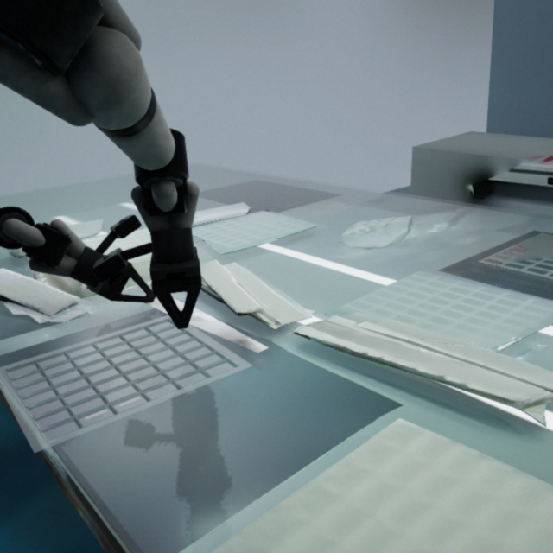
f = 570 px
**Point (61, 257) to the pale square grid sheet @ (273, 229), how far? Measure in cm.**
60.1 cm or so.

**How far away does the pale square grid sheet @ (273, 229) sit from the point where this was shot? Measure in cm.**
That's 137.2 cm.

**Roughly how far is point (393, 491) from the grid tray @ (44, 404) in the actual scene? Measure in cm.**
approx 43.5 cm

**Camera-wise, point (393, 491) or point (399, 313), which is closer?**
The nearer one is point (393, 491).

